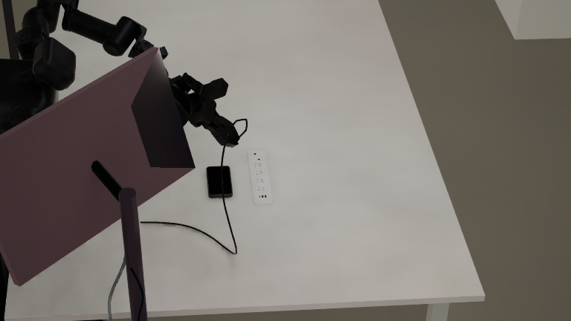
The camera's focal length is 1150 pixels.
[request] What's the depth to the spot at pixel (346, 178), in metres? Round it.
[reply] About 3.8 metres
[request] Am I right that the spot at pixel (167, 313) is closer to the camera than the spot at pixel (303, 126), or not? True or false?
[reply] True
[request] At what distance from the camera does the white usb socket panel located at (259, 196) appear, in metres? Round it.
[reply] About 3.7 metres
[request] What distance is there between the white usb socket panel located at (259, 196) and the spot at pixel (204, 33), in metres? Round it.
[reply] About 1.0 metres
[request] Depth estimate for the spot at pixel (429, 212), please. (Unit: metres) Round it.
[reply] About 3.7 metres
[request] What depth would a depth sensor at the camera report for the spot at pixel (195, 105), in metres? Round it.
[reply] About 3.3 metres
